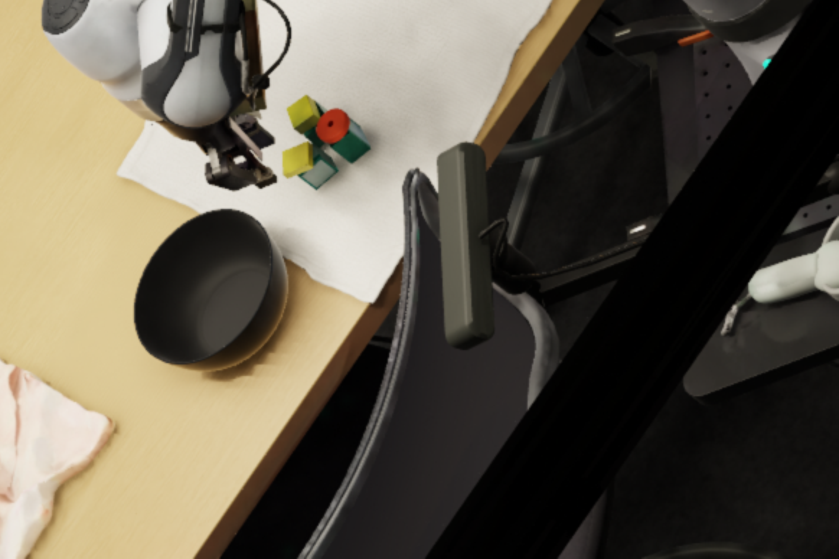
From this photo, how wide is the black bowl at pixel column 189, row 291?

17 cm

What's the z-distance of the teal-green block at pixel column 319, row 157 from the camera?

438 cm

